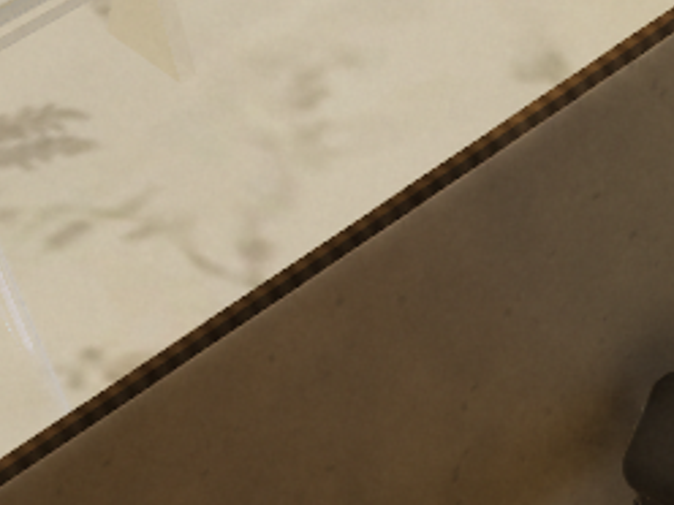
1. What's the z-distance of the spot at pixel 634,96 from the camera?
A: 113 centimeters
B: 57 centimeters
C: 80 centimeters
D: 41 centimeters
D: 41 centimeters
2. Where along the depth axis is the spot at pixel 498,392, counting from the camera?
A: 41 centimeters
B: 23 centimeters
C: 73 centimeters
A: 41 centimeters
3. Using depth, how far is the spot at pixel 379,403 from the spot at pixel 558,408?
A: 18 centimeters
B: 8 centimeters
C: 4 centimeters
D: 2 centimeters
D: 2 centimeters
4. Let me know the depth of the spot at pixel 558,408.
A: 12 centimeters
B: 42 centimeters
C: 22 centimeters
B: 42 centimeters
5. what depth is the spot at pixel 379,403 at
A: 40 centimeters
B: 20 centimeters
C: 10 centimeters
A: 40 centimeters
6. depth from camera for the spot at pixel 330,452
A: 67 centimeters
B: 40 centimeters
B: 40 centimeters
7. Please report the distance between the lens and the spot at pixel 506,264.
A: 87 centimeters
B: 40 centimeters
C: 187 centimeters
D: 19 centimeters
B: 40 centimeters
